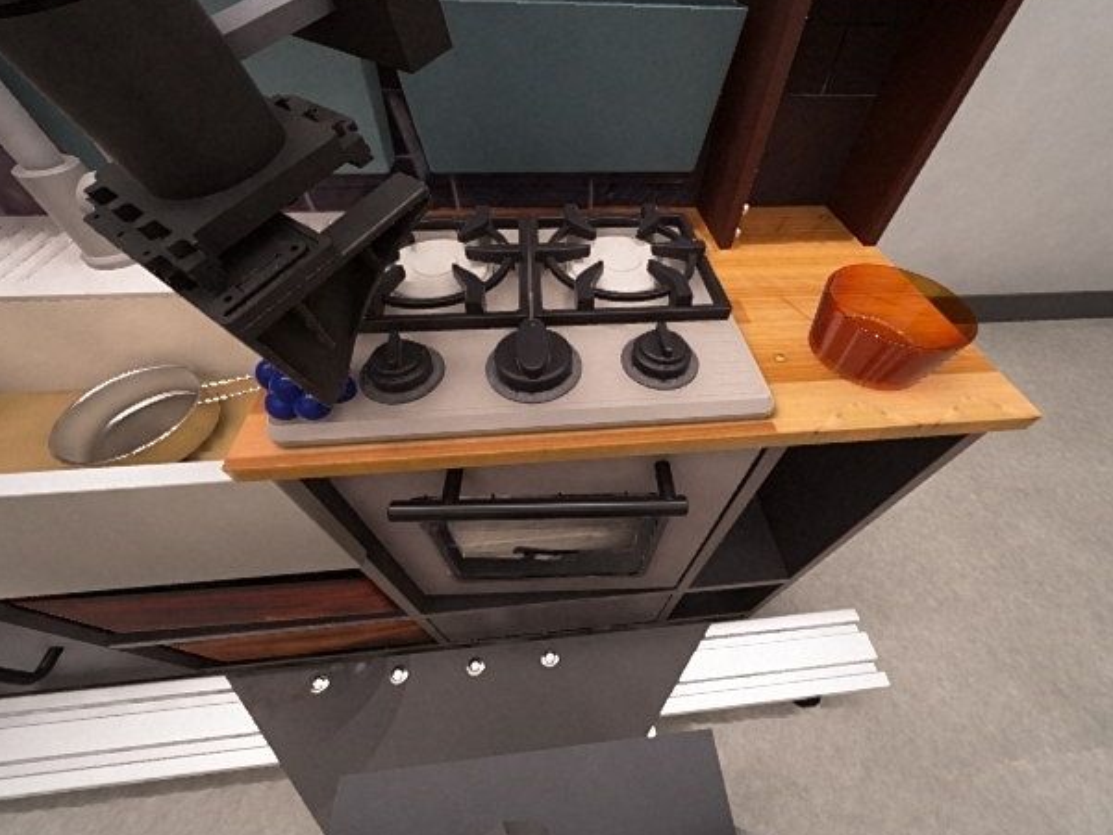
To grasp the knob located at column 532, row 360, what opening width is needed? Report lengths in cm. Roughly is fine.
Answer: 6
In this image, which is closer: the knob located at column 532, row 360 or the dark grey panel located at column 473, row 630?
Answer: knob
